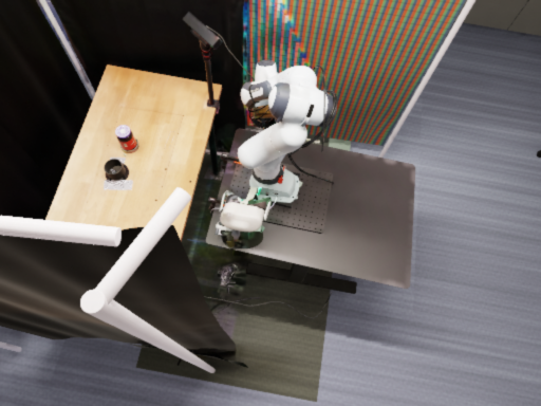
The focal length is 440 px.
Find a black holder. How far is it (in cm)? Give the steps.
Pixel: (117, 163)
Endpoints: (116, 158), (116, 180)
Size in pixels = 180 - 158 = 22 px
Actual size ≈ 10.1 cm
Depth = focal length * actual size / size in pixels = 440 * 10.1 / 22 = 202.0 cm
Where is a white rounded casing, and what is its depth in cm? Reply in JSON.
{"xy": [237, 215], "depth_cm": 171.3}
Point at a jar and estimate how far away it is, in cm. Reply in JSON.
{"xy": [128, 142], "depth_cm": 195.8}
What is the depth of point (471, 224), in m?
2.92
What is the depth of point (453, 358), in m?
2.58
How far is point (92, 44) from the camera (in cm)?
215.8
